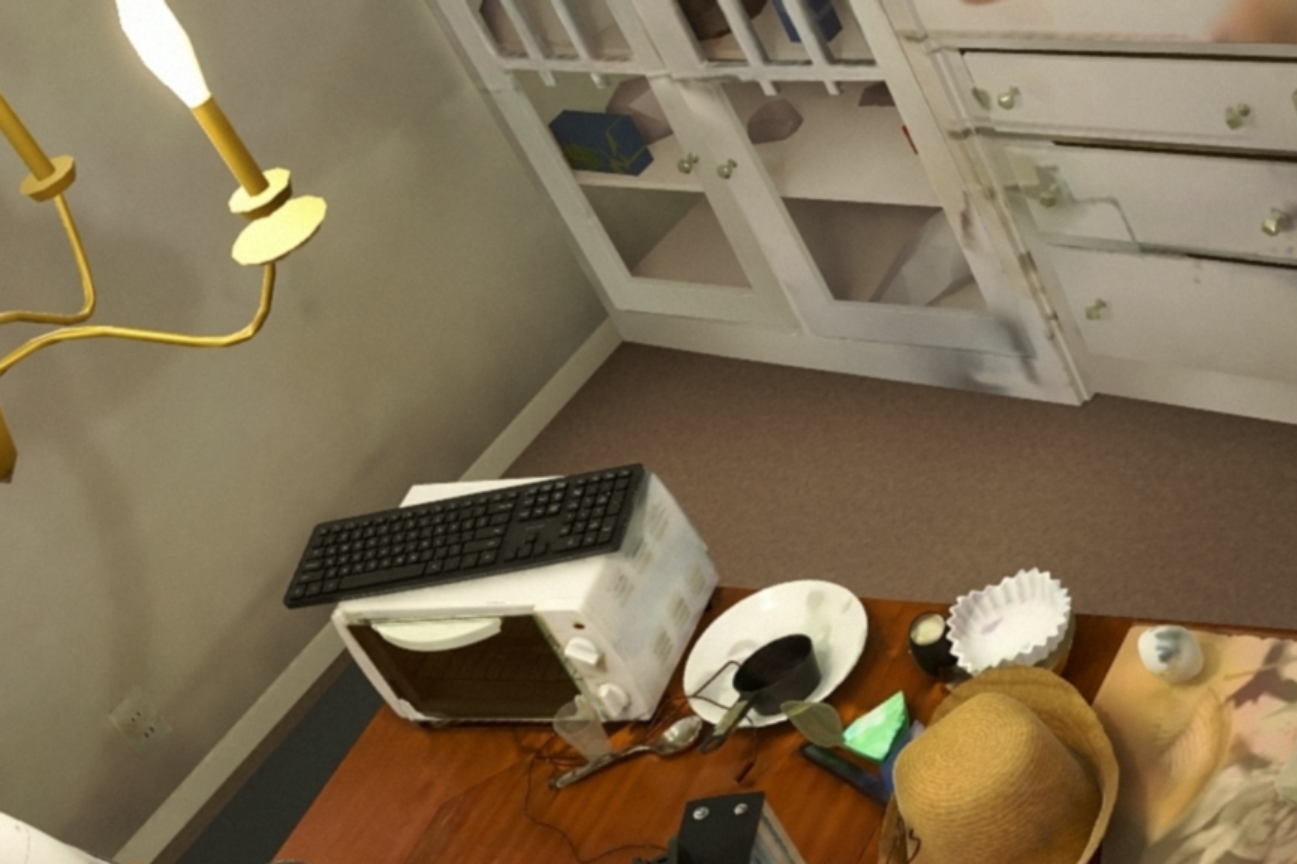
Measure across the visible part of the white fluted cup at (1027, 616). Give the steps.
Actual size ≈ 13.6 cm
Endpoints: (951, 649), (1070, 599)
Size in pixels = √((1070 − 951)² + (649 − 599)²) = 129 px
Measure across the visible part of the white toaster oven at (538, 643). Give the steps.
Actual size ≈ 42.1 cm
Endpoints: (392, 707), (715, 568)
Size in pixels = √((715 − 392)² + (707 − 568)²) = 352 px
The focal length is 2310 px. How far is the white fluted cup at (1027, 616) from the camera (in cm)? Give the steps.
Distance = focal length × actual size ÷ size in pixels = 2310 × 13.6 ÷ 129 = 243.5 cm
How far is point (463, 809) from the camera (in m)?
2.642
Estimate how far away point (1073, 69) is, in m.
3.335
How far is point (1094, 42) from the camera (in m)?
3.294
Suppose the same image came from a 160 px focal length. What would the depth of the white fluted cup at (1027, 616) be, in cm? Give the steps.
Distance = focal length × actual size ÷ size in pixels = 160 × 13.6 ÷ 129 = 16.9 cm
